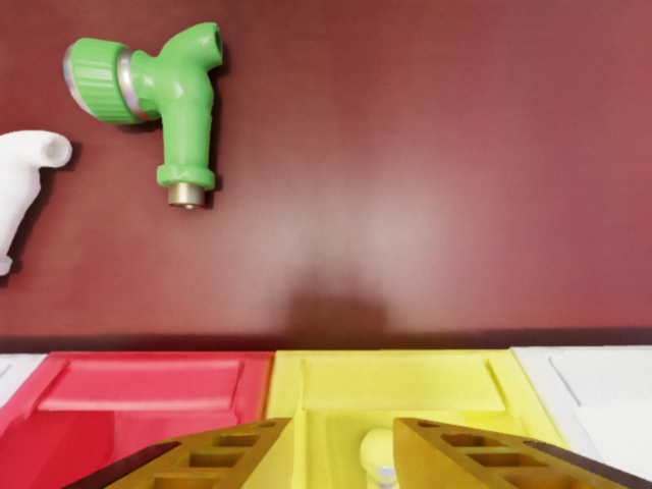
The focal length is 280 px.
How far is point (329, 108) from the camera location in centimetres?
17.8

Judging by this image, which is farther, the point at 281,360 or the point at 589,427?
the point at 589,427

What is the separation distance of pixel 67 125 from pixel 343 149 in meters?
0.183

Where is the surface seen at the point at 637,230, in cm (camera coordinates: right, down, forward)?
(19.2, -0.9, 17.1)

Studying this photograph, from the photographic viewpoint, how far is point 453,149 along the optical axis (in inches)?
6.90

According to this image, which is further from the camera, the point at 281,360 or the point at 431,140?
the point at 431,140

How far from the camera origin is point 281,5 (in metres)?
0.181

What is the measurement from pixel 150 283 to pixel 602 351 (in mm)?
254

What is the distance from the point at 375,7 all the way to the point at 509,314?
214mm

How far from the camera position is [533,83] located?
175mm

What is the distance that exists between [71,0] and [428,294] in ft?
1.002

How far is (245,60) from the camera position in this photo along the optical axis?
0.593 feet

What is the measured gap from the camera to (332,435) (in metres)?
0.169

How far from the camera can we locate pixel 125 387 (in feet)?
0.425

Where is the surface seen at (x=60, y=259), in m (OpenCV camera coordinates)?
(-0.173, 0.010, 0.180)

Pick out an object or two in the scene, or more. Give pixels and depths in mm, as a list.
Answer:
- green faucet (184, 83): 151 mm

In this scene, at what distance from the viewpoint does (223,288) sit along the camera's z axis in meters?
0.177

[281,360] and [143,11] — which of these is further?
[143,11]
